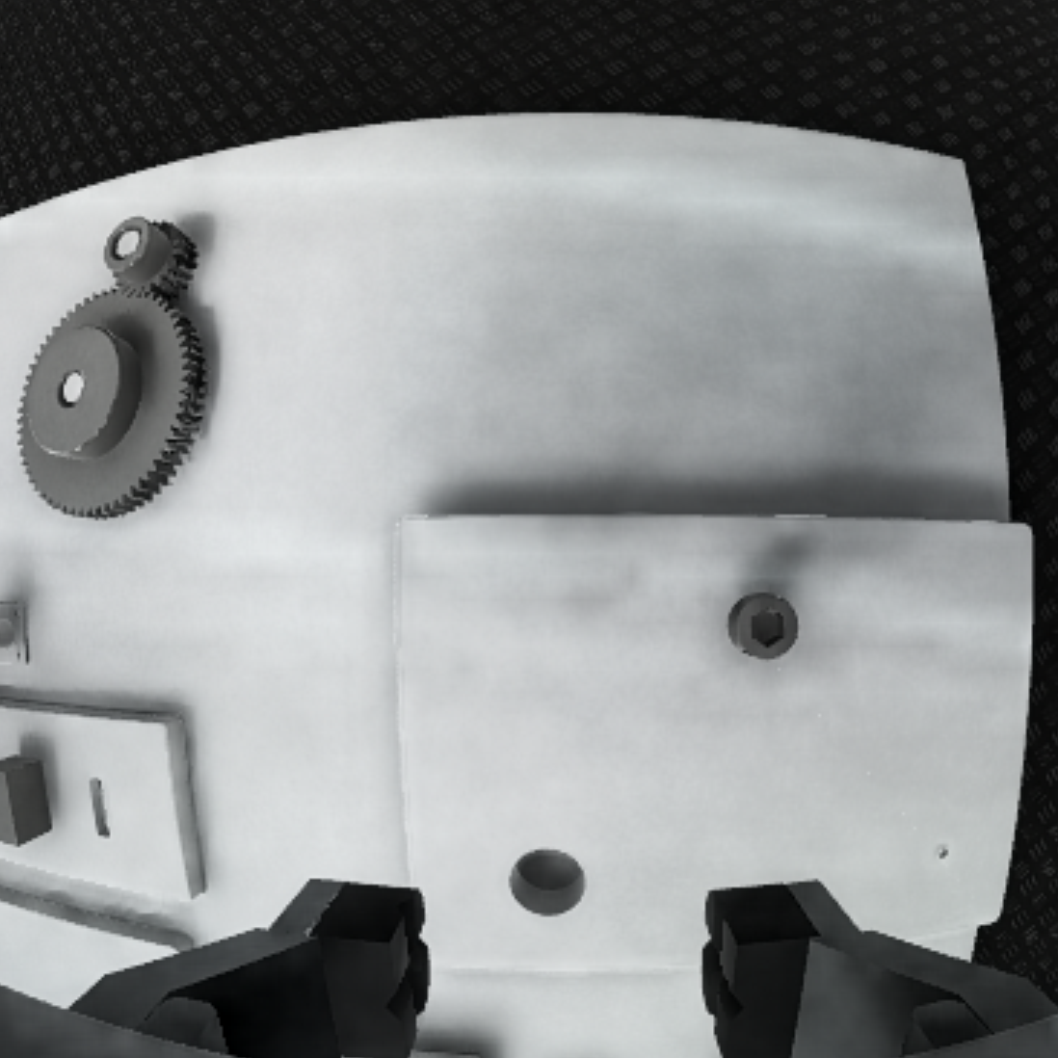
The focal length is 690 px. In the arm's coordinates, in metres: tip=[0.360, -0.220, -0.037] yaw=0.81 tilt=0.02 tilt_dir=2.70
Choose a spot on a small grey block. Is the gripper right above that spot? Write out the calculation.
Small grey block: at (1, 781)
Spot straight below the gripper: (568, 797)
Gap right in the image ≈ -0.151 m
Gap up in the image ≈ -0.007 m, after correcting for the viewing angle (in raw pixels, the point is above the landing spot)
Image right, in the arm's axes = (cos(yaw), sin(yaw)) = (cos(0.81), sin(0.81)) = (0.689, 0.724)
Image up, in the arm's axes = (-sin(yaw), cos(yaw)) = (-0.724, 0.689)
Move = gap right × image right + gap up × image up = -0.151 × (0.689, 0.724) + (-0.007) × (-0.724, 0.689) = (-0.099, -0.114) m
Target = tip + move = (0.360, -0.220) + (-0.099, -0.114) = (0.261, -0.334) m
Distance to move = √((-0.099)² + (-0.114)²) = 0.151 m
Lined up (within 0.02 m)? 0.151 ≥ 0.02, so no
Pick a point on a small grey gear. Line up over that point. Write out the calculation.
Small grey gear: at (171, 261)
Spot straight below the gripper: (568, 797)
Gap right in the image ≈ -0.105 m
Gap up in the image ≈ 0.129 m
Image right, in the arm's axes = (cos(yaw), sin(yaw)) = (cos(0.81), sin(0.81)) = (0.689, 0.724)
Image up, in the arm's axes = (-sin(yaw), cos(yaw)) = (-0.724, 0.689)
Move = gap right × image right + gap up × image up = -0.105 × (0.689, 0.724) + 0.129 × (-0.724, 0.689) = (-0.166, 0.013) m
Target = tip + move = (0.360, -0.220) + (-0.166, 0.013) = (0.194, -0.207) m
Distance to move = √((-0.166)² + 0.013²) = 0.167 m
Lined up to begin with (within 0.02 m)? 0.167 ≥ 0.02, so no
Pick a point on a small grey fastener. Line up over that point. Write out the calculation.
Small grey fastener: at (755, 628)
Spot straight below the gripper: (568, 797)
Gap right in the image ≈ 0.037 m
Gap up in the image ≈ 0.037 m
Image right, in the arm's axes = (cos(yaw), sin(yaw)) = (cos(0.81), sin(0.81)) = (0.689, 0.724)
Image up, in the arm's axes = (-sin(yaw), cos(yaw)) = (-0.724, 0.689)
Move = gap right × image right + gap up × image up = 0.037 × (0.689, 0.724) + 0.037 × (-0.724, 0.689) = (-0.001, 0.052) m
Target = tip + move = (0.360, -0.220) + (-0.001, 0.052) = (0.359, -0.168) m
Distance to move = √((-0.001)² + 0.052²) = 0.052 m
Lined up to begin with (within 0.02 m)? 0.052 ≥ 0.02, so no
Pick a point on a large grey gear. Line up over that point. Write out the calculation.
Large grey gear: at (140, 377)
Spot straight below the gripper: (568, 797)
Gap right in the image ≈ -0.109 m
Gap up in the image ≈ 0.097 m
Image right, in the arm's axes = (cos(yaw), sin(yaw)) = (cos(0.81), sin(0.81)) = (0.689, 0.724)
Image up, in the arm's axes = (-sin(yaw), cos(yaw)) = (-0.724, 0.689)
Move = gap right × image right + gap up × image up = -0.109 × (0.689, 0.724) + 0.097 × (-0.724, 0.689) = (-0.145, -0.012) m
Target = tip + move = (0.360, -0.220) + (-0.145, -0.012) = (0.215, -0.232) m
Distance to move = √((-0.145)² + (-0.012)²) = 0.145 m
Lined up to begin with (within 0.02 m)? 0.145 ≥ 0.02, so no
